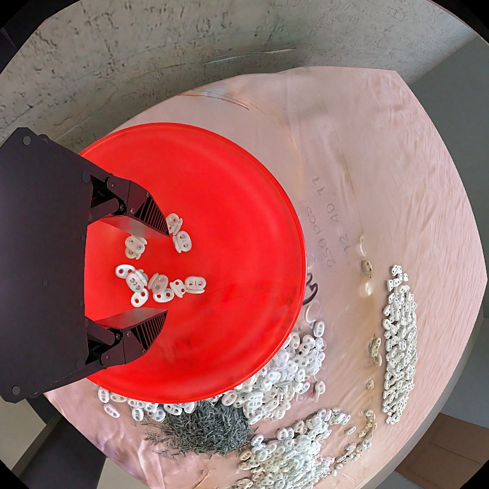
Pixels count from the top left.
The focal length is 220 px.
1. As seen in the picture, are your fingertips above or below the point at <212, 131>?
below
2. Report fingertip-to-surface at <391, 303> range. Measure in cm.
~36.6 centimeters
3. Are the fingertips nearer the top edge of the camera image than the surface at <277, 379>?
yes
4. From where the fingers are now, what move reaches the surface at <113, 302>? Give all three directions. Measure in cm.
left: 7.1 centimeters, down: 3.4 centimeters, forward: 2.5 centimeters
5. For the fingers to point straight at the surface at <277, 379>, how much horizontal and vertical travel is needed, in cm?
right: 10.3 centimeters, down: 12.9 centimeters
